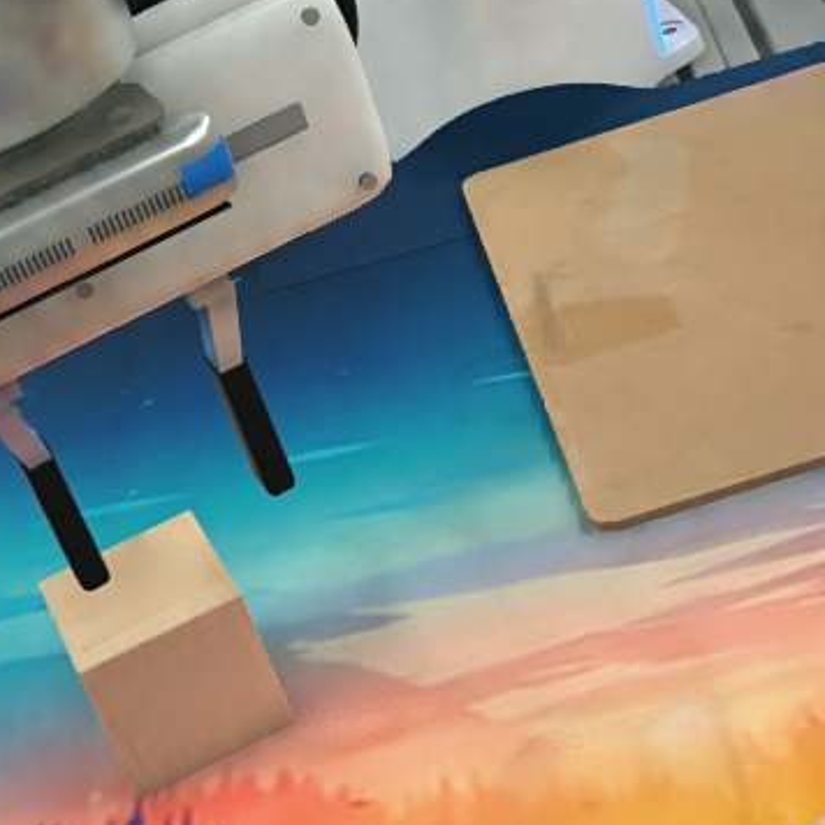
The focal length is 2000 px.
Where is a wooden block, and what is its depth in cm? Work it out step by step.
Pixel: (154, 652)
Edges: (115, 547), (222, 760)
Size in pixels = sqrt((222 - 115)**2 + (760 - 547)**2) = 238 px
True size ~ 8.1 cm
Depth = focal length * true size / size in pixels = 2000 * 8.1 / 238 = 68.1 cm
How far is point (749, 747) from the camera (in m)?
0.600
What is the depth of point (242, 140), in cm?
55.9
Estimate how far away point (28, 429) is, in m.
0.588
